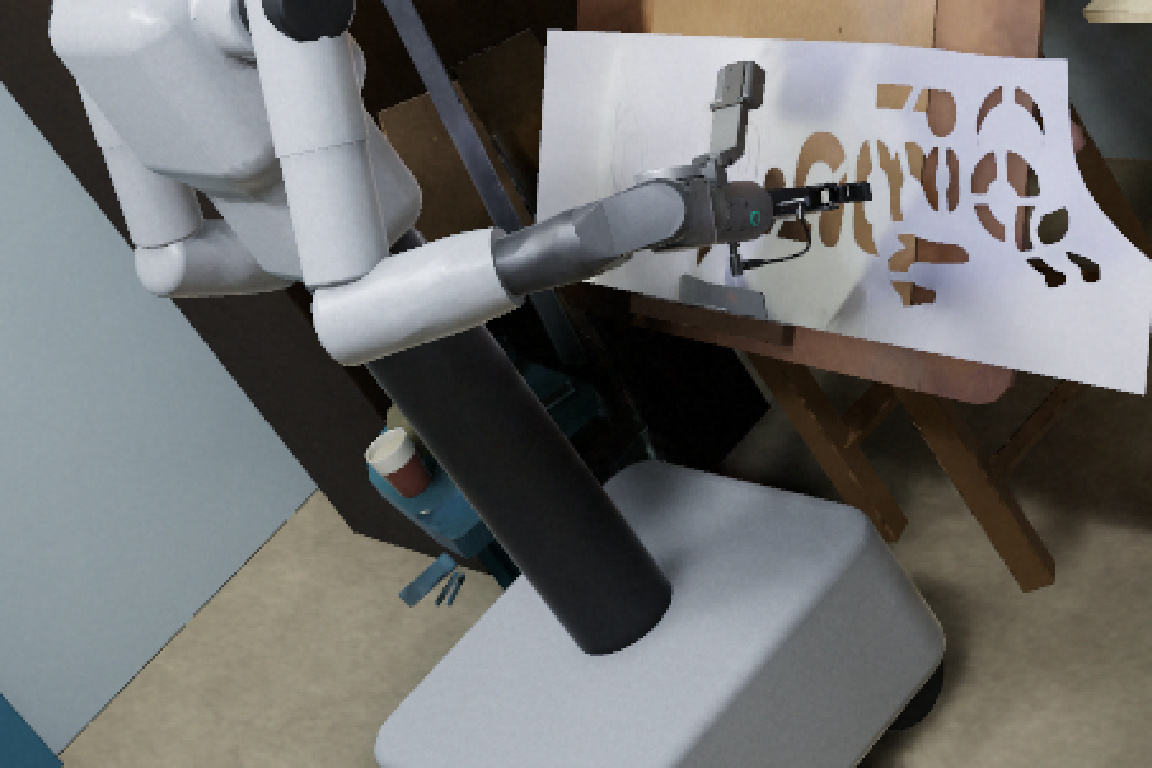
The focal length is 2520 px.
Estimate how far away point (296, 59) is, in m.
2.32
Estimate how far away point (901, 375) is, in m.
2.59
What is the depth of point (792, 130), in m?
2.75
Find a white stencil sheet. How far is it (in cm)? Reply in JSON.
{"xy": [591, 153], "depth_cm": 311.1}
